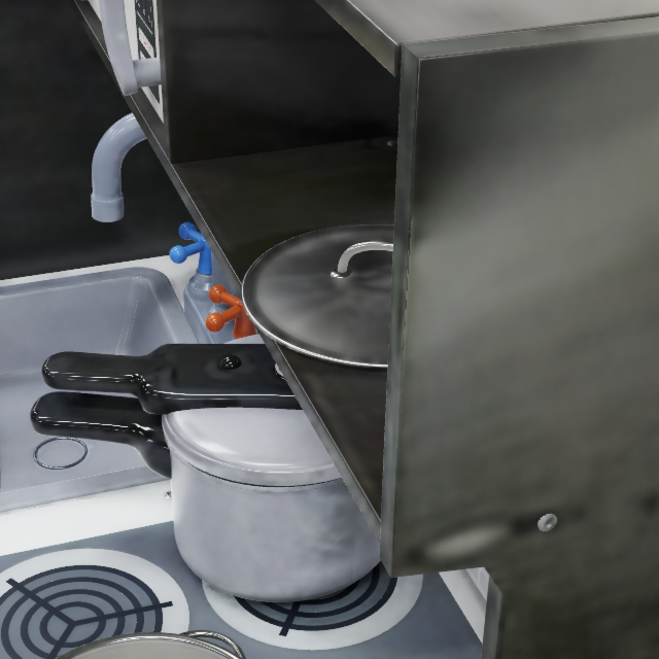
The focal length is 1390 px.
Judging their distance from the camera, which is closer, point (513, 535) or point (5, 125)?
point (513, 535)

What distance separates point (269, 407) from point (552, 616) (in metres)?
0.249

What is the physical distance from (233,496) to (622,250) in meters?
0.322

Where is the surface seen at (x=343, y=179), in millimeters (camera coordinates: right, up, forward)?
(7, 73, 674)

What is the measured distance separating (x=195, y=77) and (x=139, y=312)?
14.55 inches

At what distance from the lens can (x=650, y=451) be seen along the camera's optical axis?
1.492 ft

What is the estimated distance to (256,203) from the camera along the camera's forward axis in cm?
65.1

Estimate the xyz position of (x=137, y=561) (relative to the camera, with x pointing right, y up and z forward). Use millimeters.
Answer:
(-104, -125, 749)

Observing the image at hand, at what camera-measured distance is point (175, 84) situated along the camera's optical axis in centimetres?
66.7

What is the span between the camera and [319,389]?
1.696 ft

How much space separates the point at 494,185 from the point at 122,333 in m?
0.666

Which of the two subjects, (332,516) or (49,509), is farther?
(49,509)

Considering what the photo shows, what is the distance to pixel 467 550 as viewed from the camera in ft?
1.477

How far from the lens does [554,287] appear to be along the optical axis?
0.408 m

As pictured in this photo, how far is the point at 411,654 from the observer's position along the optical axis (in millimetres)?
691

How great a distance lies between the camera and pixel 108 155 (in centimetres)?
84.9

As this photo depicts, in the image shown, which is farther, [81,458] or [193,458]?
[81,458]

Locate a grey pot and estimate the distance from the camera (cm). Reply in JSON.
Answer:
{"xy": [240, 528], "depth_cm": 69.2}
